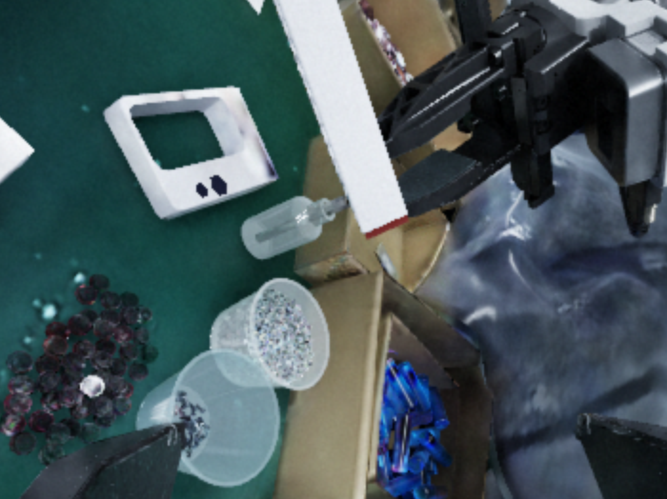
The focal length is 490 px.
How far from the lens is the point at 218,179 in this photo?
0.340m

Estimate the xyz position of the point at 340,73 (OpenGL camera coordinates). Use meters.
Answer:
(0.004, 0.053, -0.178)

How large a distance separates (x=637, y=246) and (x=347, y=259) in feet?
1.051

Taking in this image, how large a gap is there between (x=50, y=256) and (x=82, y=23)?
14.2 cm

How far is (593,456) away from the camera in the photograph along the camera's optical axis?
0.086 m

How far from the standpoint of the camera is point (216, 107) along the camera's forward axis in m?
0.372

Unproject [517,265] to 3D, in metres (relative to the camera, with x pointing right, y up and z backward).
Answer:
(0.178, -0.022, -0.460)

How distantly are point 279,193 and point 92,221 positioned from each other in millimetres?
163

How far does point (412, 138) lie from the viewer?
8.21 inches

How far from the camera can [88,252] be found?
0.273 metres

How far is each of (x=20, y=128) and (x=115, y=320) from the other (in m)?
0.101

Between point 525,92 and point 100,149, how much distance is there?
224 millimetres

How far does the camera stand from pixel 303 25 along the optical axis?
16.9cm

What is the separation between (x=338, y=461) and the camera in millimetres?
293

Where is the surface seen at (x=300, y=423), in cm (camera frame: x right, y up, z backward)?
(-2.1, -12.6, -32.9)

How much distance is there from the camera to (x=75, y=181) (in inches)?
11.12

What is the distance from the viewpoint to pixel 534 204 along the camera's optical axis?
0.249m
